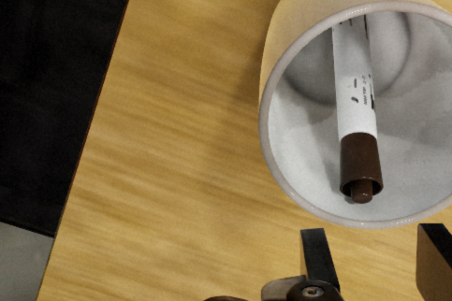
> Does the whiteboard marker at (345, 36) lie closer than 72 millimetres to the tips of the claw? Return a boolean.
false
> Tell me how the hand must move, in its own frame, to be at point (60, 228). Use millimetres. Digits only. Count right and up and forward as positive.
[-162, -68, 190]
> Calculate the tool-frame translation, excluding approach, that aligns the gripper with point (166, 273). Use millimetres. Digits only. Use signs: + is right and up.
[-97, -105]
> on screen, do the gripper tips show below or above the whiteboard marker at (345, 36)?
below
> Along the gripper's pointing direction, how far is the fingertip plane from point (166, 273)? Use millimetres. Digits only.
197
